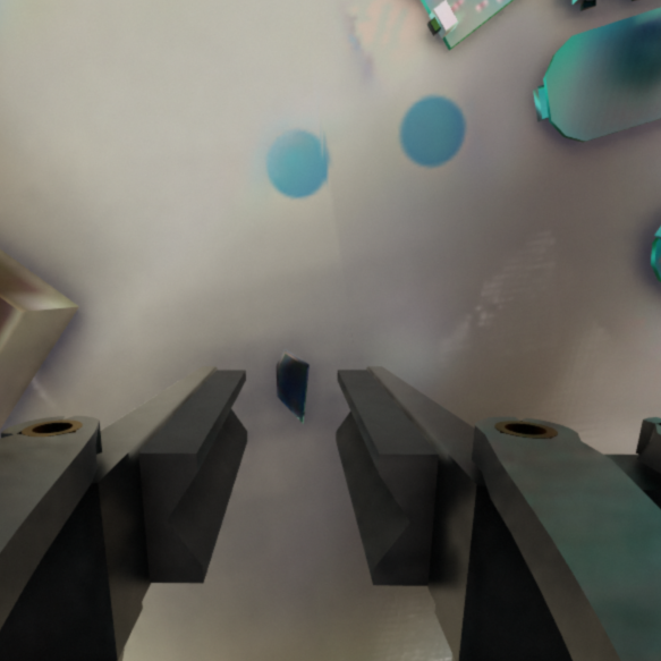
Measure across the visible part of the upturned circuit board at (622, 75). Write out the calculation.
True size ≈ 2.5 cm
Endpoints: (607, 24), (637, 125)
Size in the image = √((637 − 607)² + (125 − 24)²) = 105 px
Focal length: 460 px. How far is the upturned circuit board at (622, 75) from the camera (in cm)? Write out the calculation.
Depth = focal length × true size ÷ size in the image = 460 × 2.5 ÷ 105 = 11.0 cm
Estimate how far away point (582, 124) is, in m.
0.117
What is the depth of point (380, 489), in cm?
7.6
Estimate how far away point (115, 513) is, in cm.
5.2
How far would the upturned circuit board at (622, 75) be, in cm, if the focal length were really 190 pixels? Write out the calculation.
Depth = focal length × true size ÷ size in the image = 190 × 2.5 ÷ 105 = 4.5 cm
